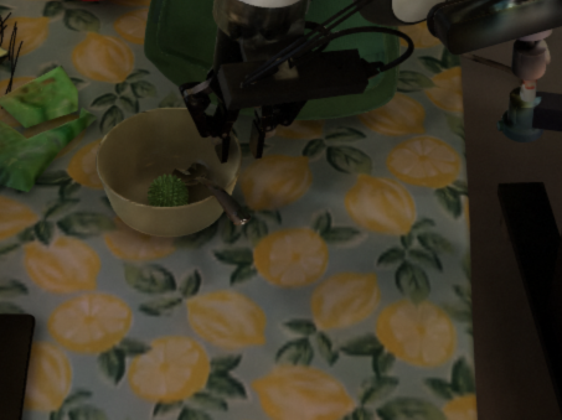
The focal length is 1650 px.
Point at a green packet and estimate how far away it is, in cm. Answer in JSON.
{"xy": [6, 159], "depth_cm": 172.7}
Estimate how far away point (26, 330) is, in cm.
156.9
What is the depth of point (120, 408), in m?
1.511
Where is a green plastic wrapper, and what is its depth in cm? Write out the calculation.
Location: (41, 100)
Edge pixels: (13, 116), (74, 85)
Size in pixels = √((74 − 13)² + (116 − 85)²) = 68 px
Real size ≈ 7.8 cm
Distance from the camera = focal length × real size ÷ size in pixels = 1650 × 7.8 ÷ 68 = 189.3 cm
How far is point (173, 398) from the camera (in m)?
1.519
